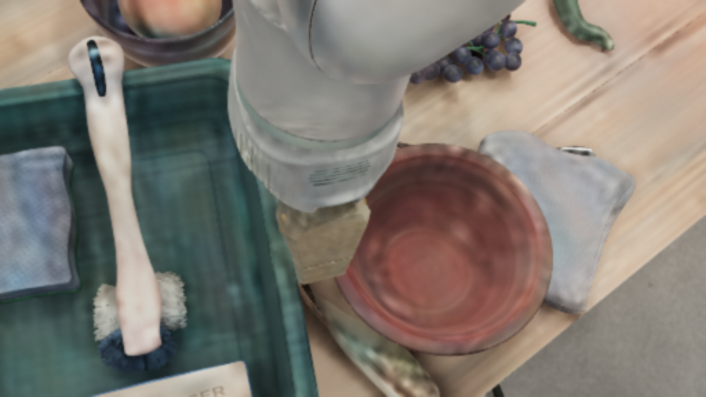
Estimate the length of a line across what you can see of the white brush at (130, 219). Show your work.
Physical size ~ 24.7 cm
Edge pixels: (113, 41), (145, 366)
Size in pixels = sqrt((145 - 113)**2 + (366 - 41)**2) = 327 px
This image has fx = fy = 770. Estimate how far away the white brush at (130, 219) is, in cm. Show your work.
Distance = focal length * physical size / size in pixels = 770 * 24.7 / 327 = 58.2 cm
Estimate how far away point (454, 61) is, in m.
0.714
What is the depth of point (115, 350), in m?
0.568
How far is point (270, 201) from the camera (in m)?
0.575
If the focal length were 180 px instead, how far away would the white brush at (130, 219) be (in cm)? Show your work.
Distance = focal length * physical size / size in pixels = 180 * 24.7 / 327 = 13.6 cm
